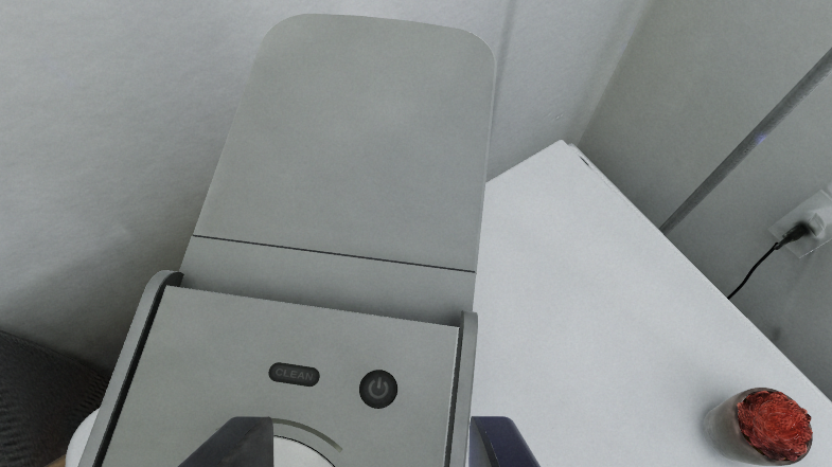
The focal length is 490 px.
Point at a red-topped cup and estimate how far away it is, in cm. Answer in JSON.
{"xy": [789, 436], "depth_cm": 37.0}
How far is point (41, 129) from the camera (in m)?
0.435
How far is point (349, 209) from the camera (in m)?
0.189
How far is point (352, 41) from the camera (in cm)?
22.2
